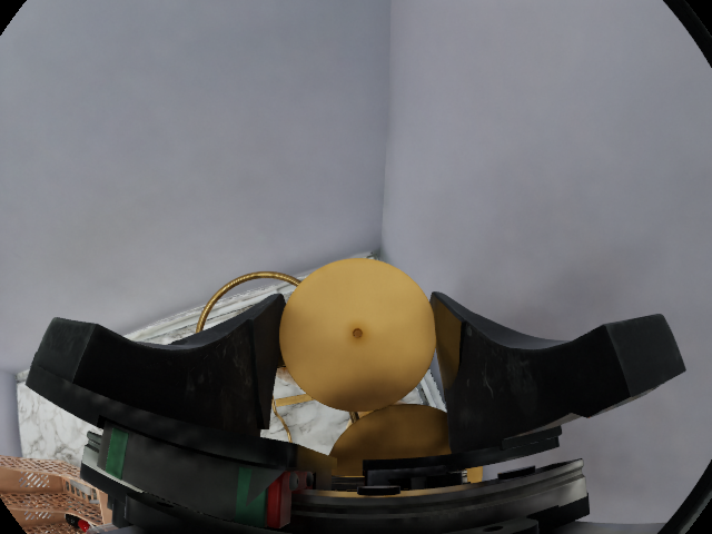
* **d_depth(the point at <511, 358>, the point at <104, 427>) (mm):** 39
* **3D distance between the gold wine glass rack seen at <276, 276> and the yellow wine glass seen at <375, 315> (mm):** 65
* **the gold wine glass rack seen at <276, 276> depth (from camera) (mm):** 167
